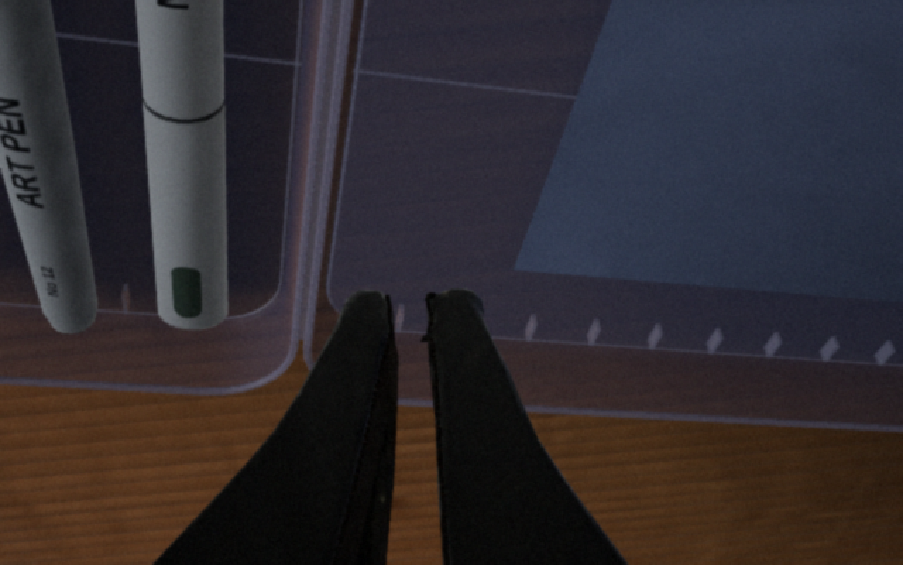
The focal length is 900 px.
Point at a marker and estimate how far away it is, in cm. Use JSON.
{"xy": [195, 55], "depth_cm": 12.4}
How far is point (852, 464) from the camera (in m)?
0.257
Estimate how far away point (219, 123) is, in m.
0.136
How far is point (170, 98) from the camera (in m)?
0.128
